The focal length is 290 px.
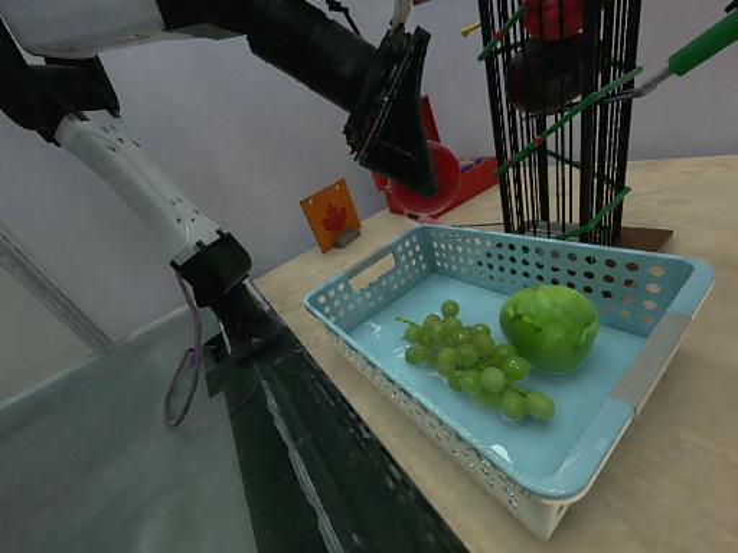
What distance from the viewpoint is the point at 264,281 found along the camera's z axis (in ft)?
2.19

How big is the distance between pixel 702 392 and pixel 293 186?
77.9cm

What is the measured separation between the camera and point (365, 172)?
2.832 feet

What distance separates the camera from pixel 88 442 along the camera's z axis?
37.8 centimetres

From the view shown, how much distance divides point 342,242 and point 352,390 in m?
0.42

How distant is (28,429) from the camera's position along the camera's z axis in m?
0.45

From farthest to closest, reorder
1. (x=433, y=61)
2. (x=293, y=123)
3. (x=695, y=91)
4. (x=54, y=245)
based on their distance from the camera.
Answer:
(x=433, y=61), (x=293, y=123), (x=54, y=245), (x=695, y=91)

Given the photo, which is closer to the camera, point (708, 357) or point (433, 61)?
point (708, 357)

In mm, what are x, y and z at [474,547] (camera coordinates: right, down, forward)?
(65, 166, 177)

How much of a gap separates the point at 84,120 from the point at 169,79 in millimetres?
345

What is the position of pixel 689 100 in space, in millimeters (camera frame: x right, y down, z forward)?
(558, -307, 504)

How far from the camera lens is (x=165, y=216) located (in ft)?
1.23

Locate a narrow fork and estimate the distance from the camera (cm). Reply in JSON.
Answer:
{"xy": [685, 62], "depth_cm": 22.0}

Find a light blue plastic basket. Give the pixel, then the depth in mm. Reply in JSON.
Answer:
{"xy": [558, 462], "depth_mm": 196}

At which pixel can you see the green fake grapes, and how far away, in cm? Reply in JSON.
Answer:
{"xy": [485, 379], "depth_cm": 22.5}

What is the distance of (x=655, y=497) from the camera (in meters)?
0.17

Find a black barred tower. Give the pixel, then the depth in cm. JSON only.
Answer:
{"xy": [611, 238], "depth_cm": 35.7}

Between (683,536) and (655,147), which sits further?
(655,147)

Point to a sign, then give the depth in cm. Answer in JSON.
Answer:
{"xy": [333, 215], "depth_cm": 68.4}

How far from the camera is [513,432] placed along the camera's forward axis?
219mm

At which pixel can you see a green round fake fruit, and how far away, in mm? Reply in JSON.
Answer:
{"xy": [554, 347], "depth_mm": 224}

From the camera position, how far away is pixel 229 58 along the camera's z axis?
2.060ft

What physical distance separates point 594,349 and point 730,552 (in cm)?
13.6
